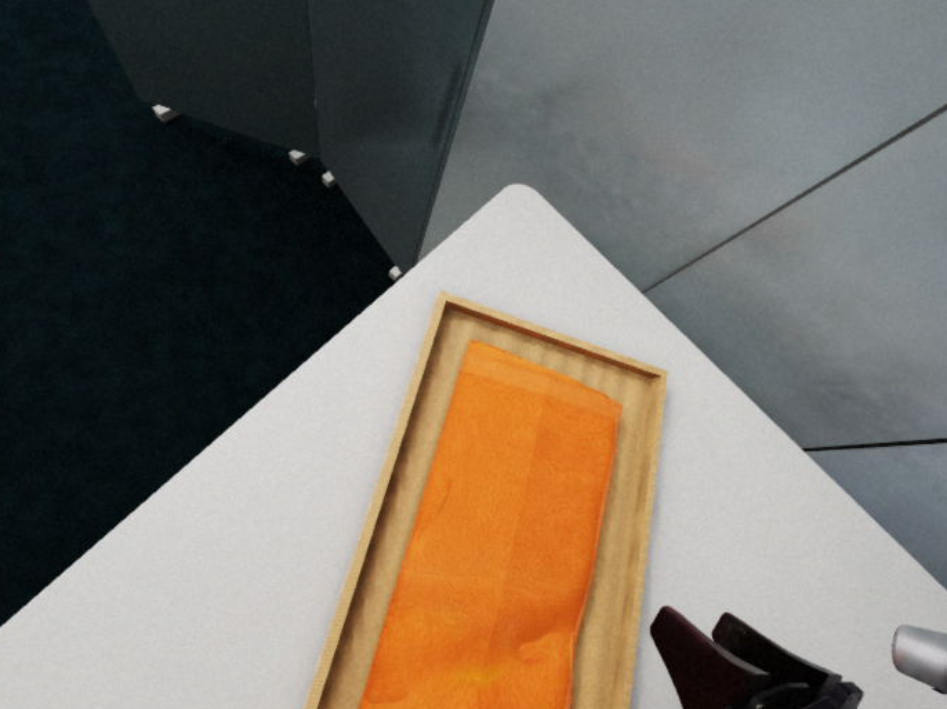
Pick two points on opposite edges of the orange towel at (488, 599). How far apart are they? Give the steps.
True size ≈ 16.3 cm
Opposite edges: (398, 572), (579, 626)
Size in the image = √((579 - 398)² + (626 - 572)²) = 189 px
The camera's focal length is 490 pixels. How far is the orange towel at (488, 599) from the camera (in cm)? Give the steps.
Depth = focal length × true size / size in the image = 490 × 16.3 / 189 = 42.3 cm
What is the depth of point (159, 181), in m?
1.12
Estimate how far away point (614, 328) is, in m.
0.56
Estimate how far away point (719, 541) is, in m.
0.52
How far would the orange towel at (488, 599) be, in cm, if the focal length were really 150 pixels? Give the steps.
Depth = focal length × true size / size in the image = 150 × 16.3 / 189 = 12.9 cm
